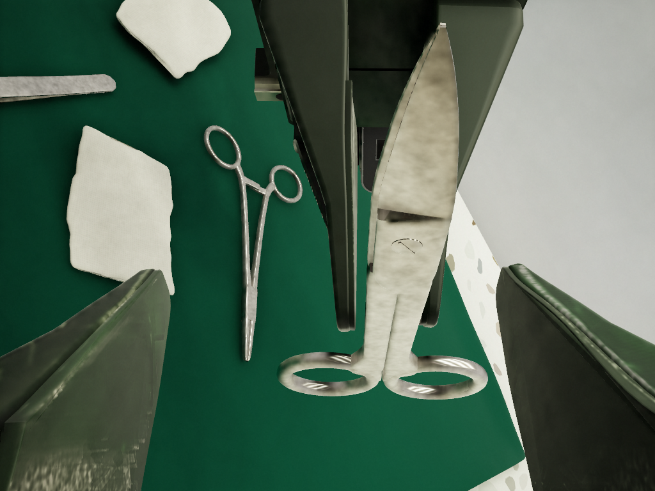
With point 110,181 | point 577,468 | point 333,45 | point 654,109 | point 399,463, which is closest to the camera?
point 577,468

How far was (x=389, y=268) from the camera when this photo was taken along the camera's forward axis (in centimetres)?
12.6

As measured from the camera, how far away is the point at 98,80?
14.38 inches

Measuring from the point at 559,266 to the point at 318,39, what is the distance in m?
0.47

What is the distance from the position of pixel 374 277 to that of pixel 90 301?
210mm

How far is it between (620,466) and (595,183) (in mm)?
509

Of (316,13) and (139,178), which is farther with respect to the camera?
(139,178)

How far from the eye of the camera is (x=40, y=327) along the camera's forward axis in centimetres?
28.7

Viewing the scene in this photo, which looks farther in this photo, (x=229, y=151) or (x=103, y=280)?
(x=229, y=151)

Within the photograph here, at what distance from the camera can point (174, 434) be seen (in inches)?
12.15

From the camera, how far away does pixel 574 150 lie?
1.852ft

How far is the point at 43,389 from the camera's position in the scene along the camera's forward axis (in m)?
0.09

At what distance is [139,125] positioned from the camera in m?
0.38

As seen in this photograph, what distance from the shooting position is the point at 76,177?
32.7 cm

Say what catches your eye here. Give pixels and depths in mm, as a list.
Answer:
- silver scissors (407, 239): 116 mm
- silver instrument (41, 84): 336 mm
- silver surgical clamp (251, 300): 370 mm

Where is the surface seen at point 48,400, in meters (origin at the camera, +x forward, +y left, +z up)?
(0.088, 0.034, -0.019)

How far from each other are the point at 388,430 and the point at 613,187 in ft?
0.91

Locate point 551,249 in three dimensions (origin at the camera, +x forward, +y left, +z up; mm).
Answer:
(589, -182, -3)
